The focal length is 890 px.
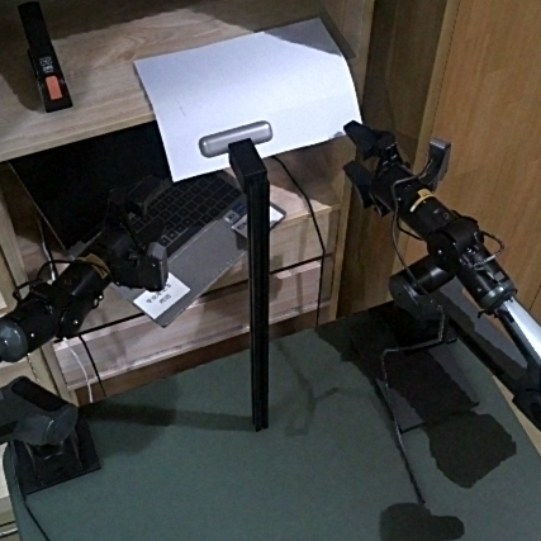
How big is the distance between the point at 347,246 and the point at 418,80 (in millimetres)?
610

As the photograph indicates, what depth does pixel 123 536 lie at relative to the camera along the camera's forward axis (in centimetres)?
127.0

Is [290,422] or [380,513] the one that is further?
[290,422]

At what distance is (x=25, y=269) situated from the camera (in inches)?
60.09

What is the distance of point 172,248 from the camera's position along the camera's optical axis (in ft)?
5.039

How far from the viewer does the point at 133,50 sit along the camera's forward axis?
134.3 cm

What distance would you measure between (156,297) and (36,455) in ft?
1.127

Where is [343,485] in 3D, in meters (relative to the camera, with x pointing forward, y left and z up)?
(1.315, -0.109, -0.318)

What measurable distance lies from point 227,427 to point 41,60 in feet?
1.984

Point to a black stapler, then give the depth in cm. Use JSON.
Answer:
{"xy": [48, 71], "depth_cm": 123.9}

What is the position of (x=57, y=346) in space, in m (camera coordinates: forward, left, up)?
(1.649, 0.393, -0.140)

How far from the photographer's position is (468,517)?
50.71 inches

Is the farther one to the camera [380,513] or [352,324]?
[352,324]

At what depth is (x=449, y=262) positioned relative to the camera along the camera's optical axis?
1211mm

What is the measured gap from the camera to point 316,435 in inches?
53.62

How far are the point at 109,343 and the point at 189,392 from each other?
344mm

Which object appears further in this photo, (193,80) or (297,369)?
(297,369)

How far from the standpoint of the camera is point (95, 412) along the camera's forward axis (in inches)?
54.43
